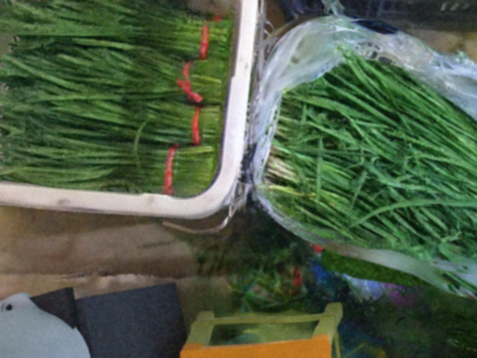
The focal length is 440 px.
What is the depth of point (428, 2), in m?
0.860
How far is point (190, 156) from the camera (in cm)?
72.2
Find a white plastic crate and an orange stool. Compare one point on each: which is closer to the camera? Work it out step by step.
White plastic crate: at (115, 205), depth ≈ 54.2 cm
Orange stool: at (205, 323), depth ≈ 76.5 cm
Depths: 54.2 < 76.5
Closer: white plastic crate
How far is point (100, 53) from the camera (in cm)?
72.9
